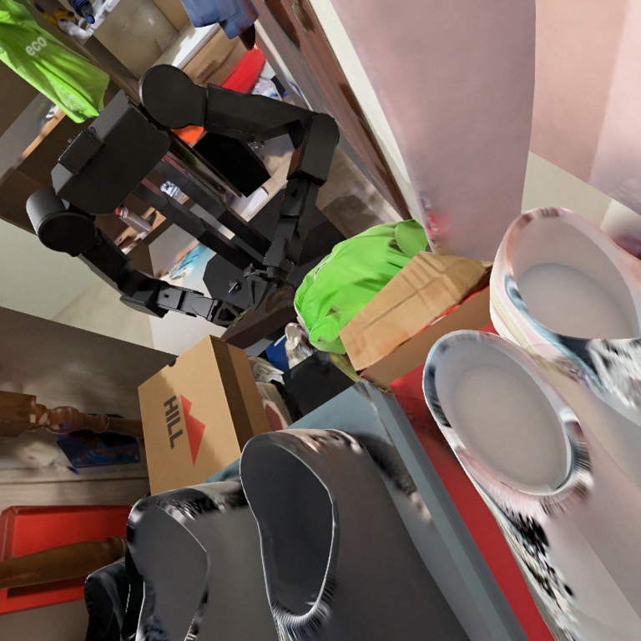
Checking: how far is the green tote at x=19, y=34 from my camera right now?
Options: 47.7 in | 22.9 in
47.7 in
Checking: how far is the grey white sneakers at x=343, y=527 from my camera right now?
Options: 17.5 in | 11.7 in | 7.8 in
7.8 in
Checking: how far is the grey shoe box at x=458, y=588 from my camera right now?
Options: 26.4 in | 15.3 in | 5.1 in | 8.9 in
8.9 in
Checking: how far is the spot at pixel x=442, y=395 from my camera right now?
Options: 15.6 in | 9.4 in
9.4 in
